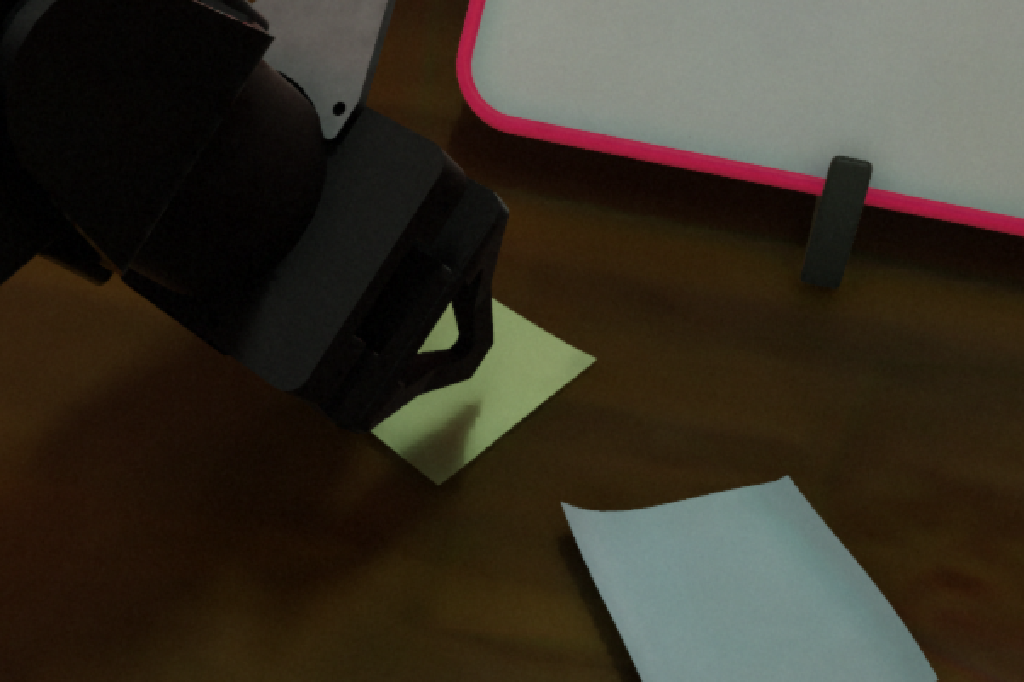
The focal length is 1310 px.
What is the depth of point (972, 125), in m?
0.436
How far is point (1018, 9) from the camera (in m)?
0.434
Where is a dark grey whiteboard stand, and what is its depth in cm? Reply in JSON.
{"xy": [819, 269], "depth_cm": 44.1}
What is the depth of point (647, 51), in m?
0.458
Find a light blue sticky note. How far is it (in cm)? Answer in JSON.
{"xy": [691, 582], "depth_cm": 35.4}
